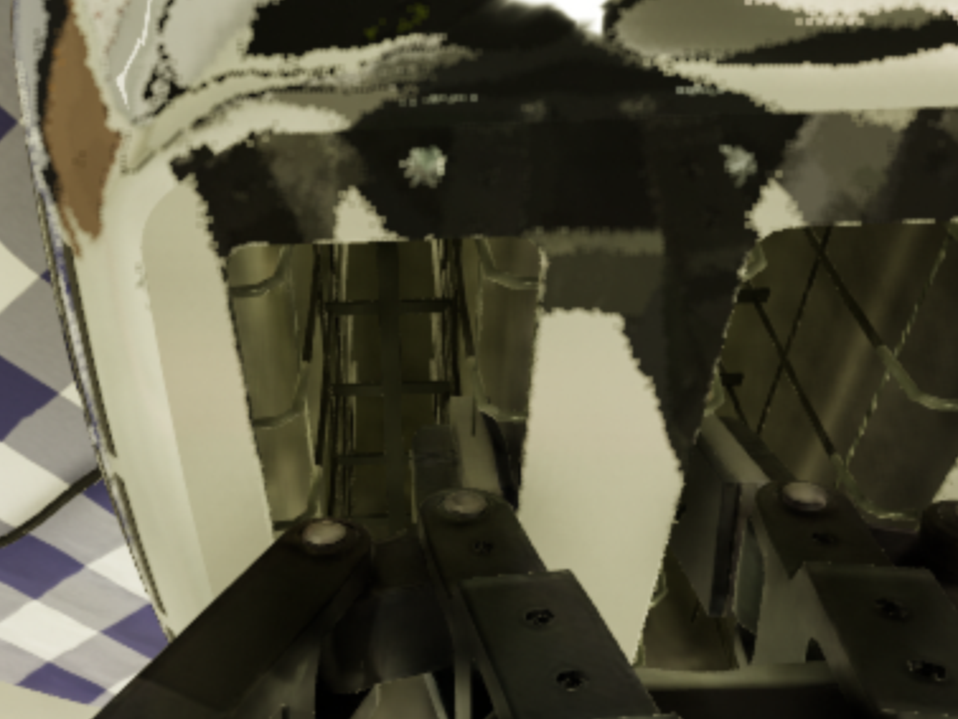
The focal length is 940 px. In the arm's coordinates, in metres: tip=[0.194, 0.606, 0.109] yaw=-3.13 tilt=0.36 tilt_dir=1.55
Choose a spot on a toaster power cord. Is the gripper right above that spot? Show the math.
Toaster power cord: at (74, 491)
Going straight down, the gripper lands at: (507, 154)
Error right in the picture ≈ -0.172 m
Error up in the picture ≈ -0.187 m
Picture right, in the arm's axes = (cos(yaw), sin(yaw)) = (cos(-3.13), sin(-3.13)) = (-1.000, -0.012)
Picture up, in the arm's axes = (-sin(yaw), cos(yaw)) = (0.012, -1.000)
Move = error right × picture right + error up × picture up = -0.172 × (-1.000, -0.012) + (-0.187) × (0.012, -1.000) = (0.170, 0.189) m
New position = tip + move = (0.194, 0.606) + (0.170, 0.189) = (0.364, 0.795) m
Length of the move = √(0.170² + 0.189²) = 0.254 m
Lined up (within 0.02 m)? 0.254 ≥ 0.02, so no
